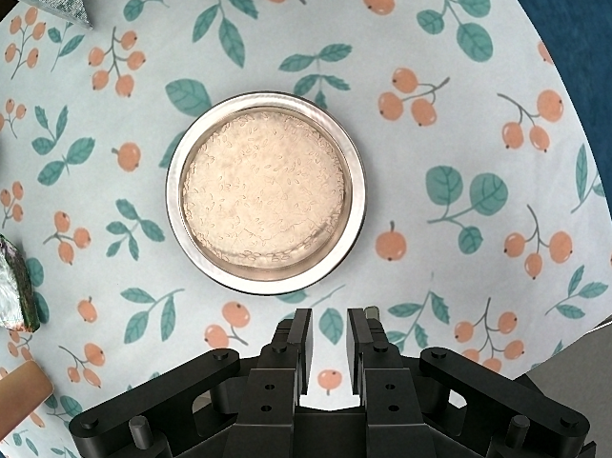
Identify whether the metal bowl located at (284, 281) is left or right of the gripper in the image.
left
How far must you still advance to be level with the metal bowl located at (284, 281) (mm)? Just the number.
89
displacement to the point at (547, 235), fingertip origin, gripper axes
[mm]
right 188, up 25, forward 126
For the fingertips to meet the point at (77, 209), what sideways, vertical and forward/back shift is required (mm)?
left 223, up 47, forward 125
How far must I push the gripper forward so the fingertips line up with the point at (575, 158) (mm)? Just the number.
126
What's the horizontal offset of the point at (575, 158) from the tool tip in this view (mm)?
right 214
According to the camera on the gripper, do we move up or down to point at the point at (575, 158)?
up
